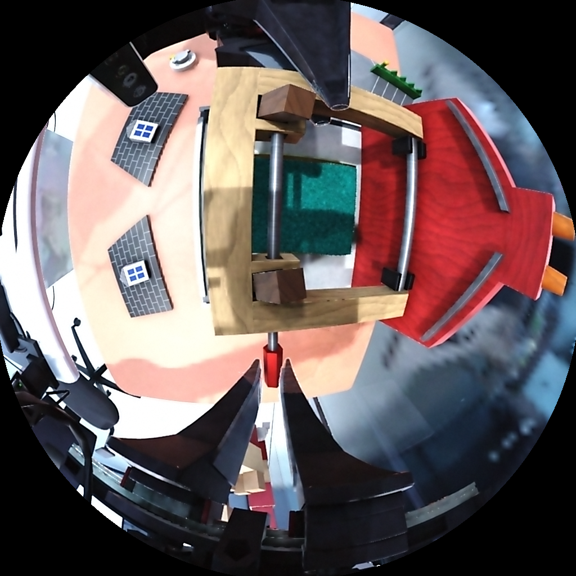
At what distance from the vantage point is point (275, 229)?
2.92 inches

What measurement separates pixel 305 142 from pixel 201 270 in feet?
0.403

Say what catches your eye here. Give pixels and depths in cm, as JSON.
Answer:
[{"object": "roof panel", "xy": [133, 255], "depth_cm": 18.4}, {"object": "rod", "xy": [275, 153], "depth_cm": 6.4}, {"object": "brown wooden bar", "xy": [273, 282], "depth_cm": 6.1}]

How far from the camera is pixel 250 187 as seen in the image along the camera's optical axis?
64 millimetres

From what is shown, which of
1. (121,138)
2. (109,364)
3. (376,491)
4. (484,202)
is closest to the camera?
(376,491)

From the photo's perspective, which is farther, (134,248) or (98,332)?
(98,332)

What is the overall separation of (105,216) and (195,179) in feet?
0.530

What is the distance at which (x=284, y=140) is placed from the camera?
68 millimetres

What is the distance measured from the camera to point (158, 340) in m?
0.234

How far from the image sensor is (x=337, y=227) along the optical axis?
0.138 metres

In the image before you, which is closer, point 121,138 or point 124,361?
point 121,138

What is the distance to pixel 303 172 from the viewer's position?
120 mm

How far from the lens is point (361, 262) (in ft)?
0.502

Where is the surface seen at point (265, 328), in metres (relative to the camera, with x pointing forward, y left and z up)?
(0.085, 0.010, -0.017)

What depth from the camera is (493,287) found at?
0.051 metres

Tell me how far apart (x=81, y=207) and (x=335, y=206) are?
30.0cm

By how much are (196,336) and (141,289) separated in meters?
0.095

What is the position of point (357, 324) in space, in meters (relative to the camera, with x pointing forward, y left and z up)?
(0.291, -0.106, -0.055)
